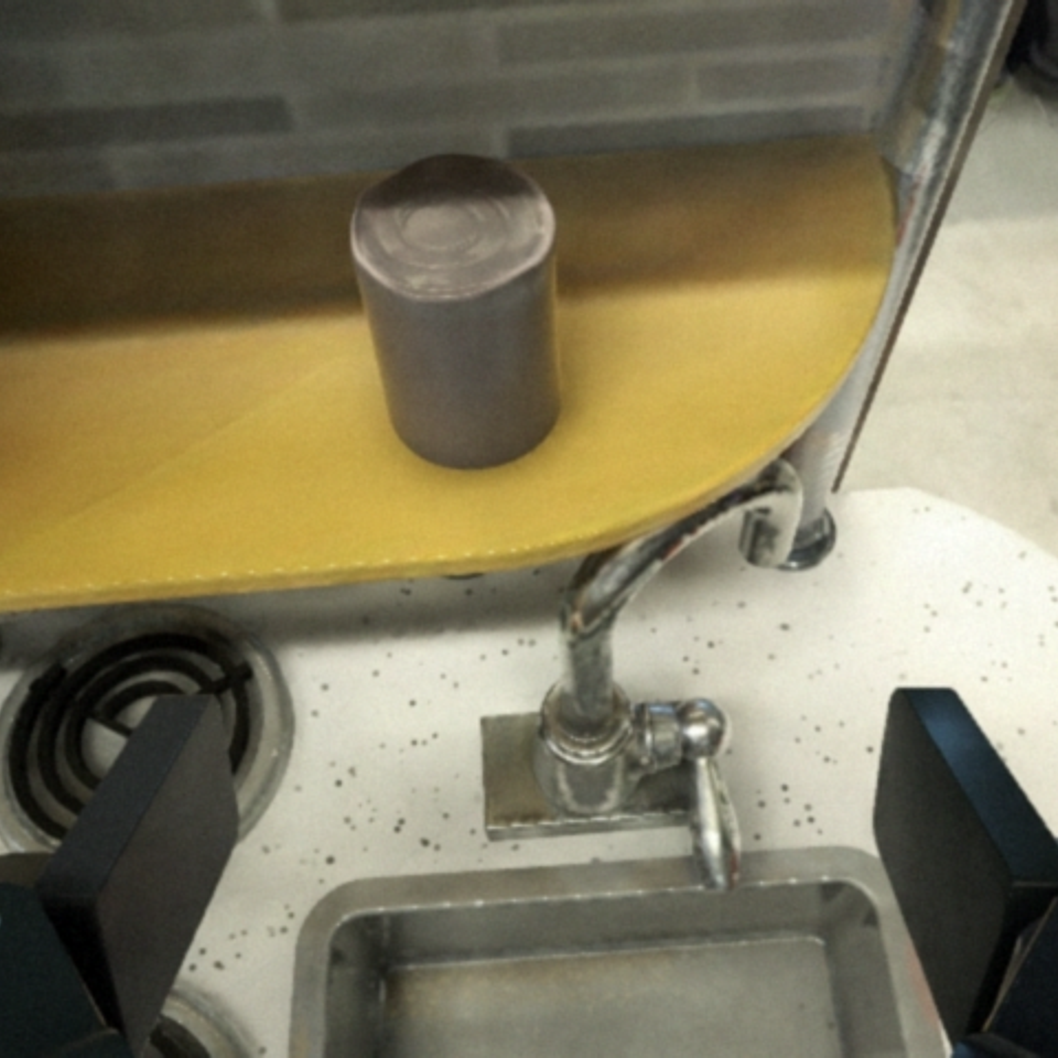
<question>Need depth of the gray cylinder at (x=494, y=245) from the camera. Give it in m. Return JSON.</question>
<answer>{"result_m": 0.222}</answer>
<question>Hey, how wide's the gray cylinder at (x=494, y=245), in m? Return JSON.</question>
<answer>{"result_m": 0.041}</answer>
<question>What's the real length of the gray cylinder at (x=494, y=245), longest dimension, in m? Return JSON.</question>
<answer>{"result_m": 0.072}</answer>
